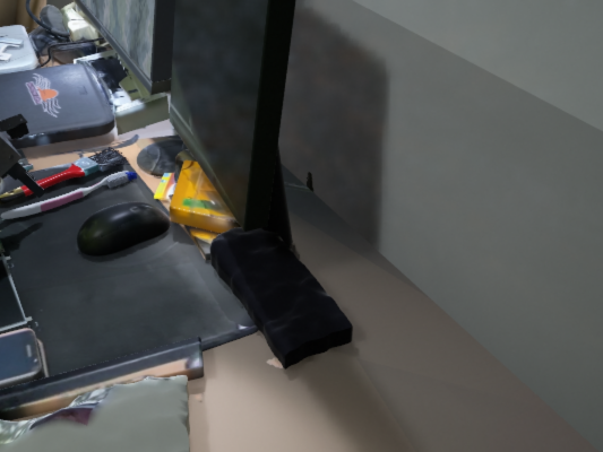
### When you look at this photo, can you tell me which of the two, the black mouse located at (105,228) or the red paintbrush located at (84,167), is positioned farther away from the camera that took it?
Of the black mouse located at (105,228) and the red paintbrush located at (84,167), the one sitting further away is the red paintbrush.

### Looking at this photo, what's the depth of the surface at (79,110) in meters? Roughly is fine.
The distance between the lens and the surface at (79,110) is 1.33 m.

### closer one? the surface at (181,319) / the surface at (78,127)
Weighing the surface at (181,319) against the surface at (78,127) for camera distance, the nearer is the surface at (181,319).

### At what distance from the camera does the surface at (32,142) appear in meters? Roughly is fine.
By my estimate, the surface at (32,142) is 1.26 m from the camera.

